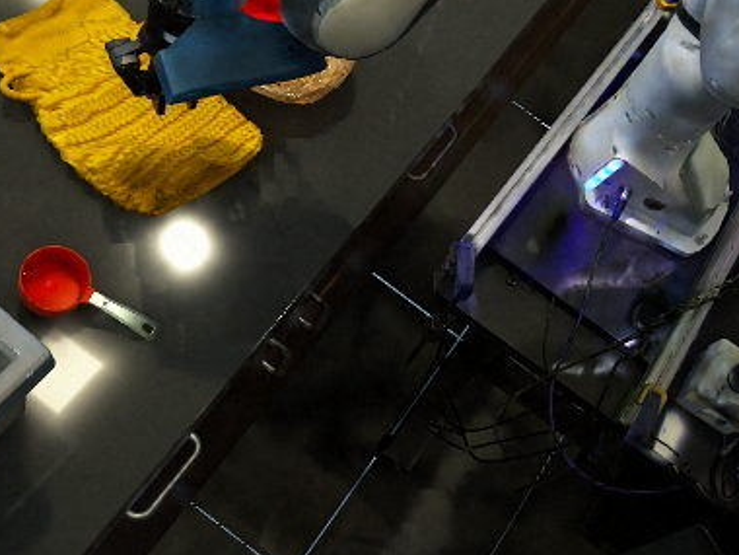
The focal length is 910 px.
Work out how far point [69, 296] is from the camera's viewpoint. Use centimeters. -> 88
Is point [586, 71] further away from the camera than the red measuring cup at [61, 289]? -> yes
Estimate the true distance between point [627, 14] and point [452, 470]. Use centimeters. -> 134
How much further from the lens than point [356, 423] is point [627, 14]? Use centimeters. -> 57
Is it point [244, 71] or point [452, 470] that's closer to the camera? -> point [244, 71]
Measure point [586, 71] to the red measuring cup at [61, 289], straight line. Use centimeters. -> 174
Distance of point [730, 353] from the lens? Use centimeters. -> 104
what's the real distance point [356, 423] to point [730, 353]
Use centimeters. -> 93
